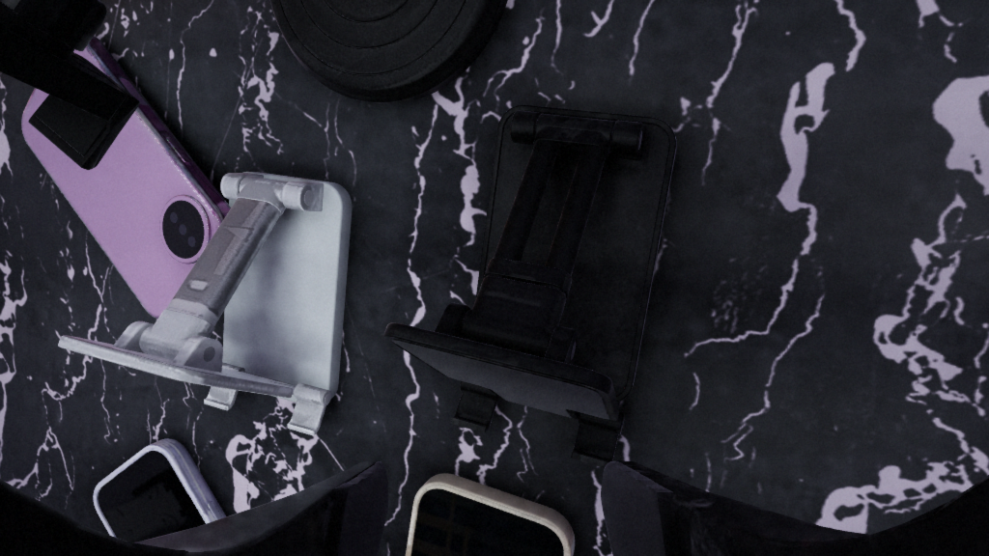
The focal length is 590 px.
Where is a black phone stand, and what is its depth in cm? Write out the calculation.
Position in the image: (606, 166)
Opposite edges: (497, 401), (572, 109)
Apparent size = sqrt((572 - 497)^2 + (401 - 109)^2) = 301 px
True size: about 11.4 cm
Distance = focal length * true size / apparent size = 590 * 11.4 / 301 = 22.3 cm
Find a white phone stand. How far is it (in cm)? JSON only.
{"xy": [268, 226], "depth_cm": 25.9}
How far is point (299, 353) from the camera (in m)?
0.29
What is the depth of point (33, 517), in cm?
3.7
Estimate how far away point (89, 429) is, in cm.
36.1
